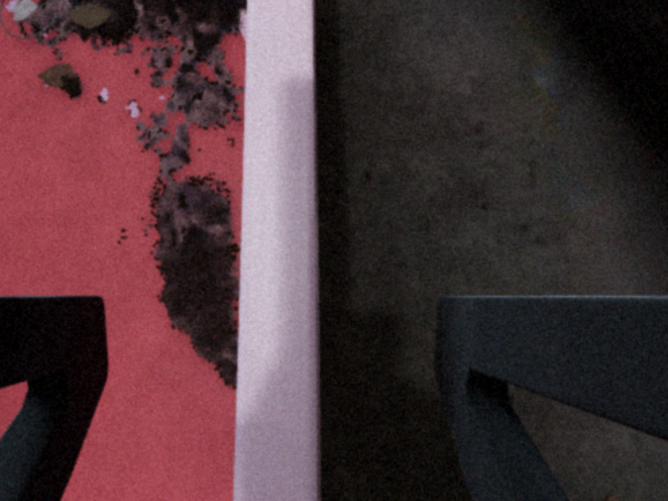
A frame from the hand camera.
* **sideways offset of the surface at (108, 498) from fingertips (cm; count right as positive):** -9.1
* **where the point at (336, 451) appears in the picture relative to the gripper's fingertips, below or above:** below
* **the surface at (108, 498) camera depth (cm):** 26.0
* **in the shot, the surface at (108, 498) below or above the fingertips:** below
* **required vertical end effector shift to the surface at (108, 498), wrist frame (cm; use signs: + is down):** +16.2
